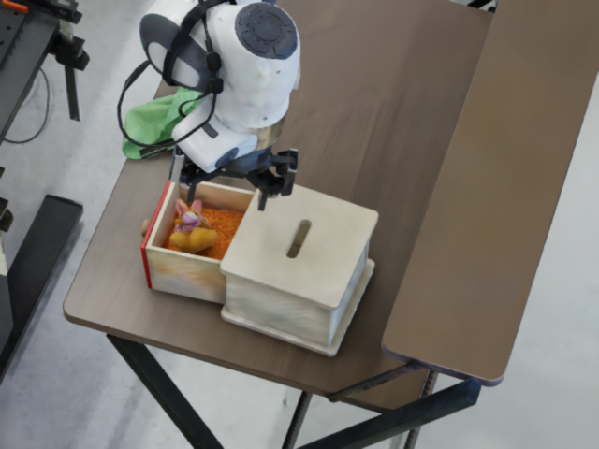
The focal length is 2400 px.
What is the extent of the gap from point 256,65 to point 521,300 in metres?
0.47

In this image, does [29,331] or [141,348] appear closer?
[141,348]

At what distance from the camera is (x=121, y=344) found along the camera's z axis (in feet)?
9.66

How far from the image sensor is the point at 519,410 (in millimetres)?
3676

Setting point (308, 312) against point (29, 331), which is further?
point (29, 331)

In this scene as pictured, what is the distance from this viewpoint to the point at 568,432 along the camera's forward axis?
365.8 centimetres

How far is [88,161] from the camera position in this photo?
390.3cm

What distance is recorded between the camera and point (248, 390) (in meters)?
3.68

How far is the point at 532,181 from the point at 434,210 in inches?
5.06

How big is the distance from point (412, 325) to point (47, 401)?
40.37 inches

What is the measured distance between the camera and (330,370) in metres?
2.89

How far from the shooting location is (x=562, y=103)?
297.2 cm

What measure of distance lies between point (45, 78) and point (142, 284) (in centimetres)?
110.8

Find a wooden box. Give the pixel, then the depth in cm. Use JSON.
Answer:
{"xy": [277, 287], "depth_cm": 282.3}

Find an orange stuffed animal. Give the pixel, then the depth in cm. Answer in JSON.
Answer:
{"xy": [185, 239], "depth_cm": 288.7}

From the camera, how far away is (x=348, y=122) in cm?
310.2

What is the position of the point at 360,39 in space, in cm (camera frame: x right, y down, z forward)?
(8.1, -24.5, 317.9)

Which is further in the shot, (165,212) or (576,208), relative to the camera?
(576,208)

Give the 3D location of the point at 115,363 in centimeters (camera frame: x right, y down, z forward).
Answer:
(-28.3, 21.4, 369.6)
